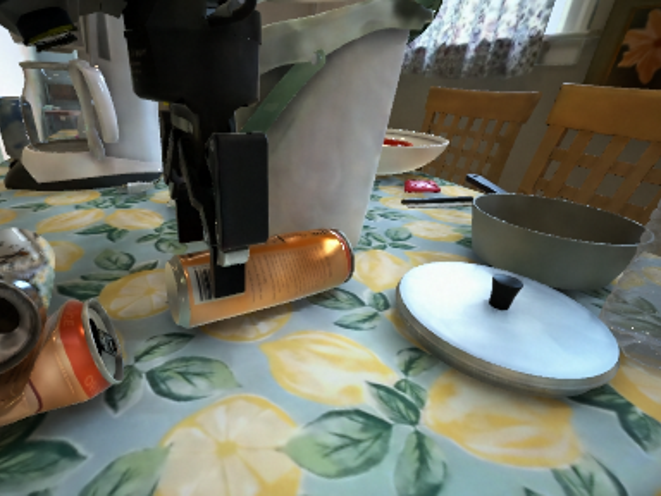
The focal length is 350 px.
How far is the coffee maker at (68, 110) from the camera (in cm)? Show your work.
Physical size: about 13.4 cm
Opposite edges: (67, 62), (70, 152)
Size in the image = sqrt((70 - 67)^2 + (152 - 62)^2) = 90 px
Depth = focal length * physical size / size in the image = 350 * 13.4 / 90 = 52.1 cm
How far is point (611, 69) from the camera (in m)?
1.175
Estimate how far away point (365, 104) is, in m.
0.319
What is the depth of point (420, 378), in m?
0.229
